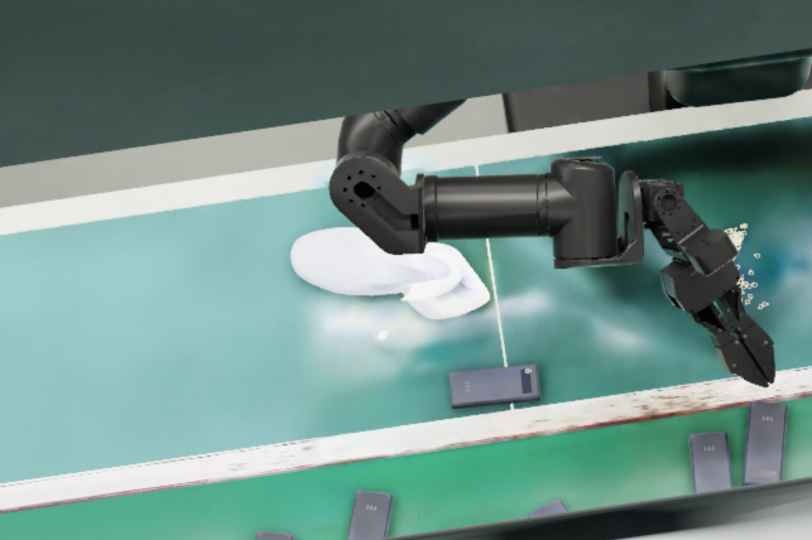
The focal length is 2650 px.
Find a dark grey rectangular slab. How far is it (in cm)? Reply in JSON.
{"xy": [518, 386], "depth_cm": 332.8}
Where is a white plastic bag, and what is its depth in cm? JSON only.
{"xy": [345, 252], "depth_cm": 338.6}
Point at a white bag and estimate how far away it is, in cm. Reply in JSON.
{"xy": [448, 300], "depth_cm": 335.1}
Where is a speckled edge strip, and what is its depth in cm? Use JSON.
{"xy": [547, 415], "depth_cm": 332.0}
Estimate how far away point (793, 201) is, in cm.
341.5
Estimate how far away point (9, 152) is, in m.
2.744
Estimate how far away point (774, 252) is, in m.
3.388
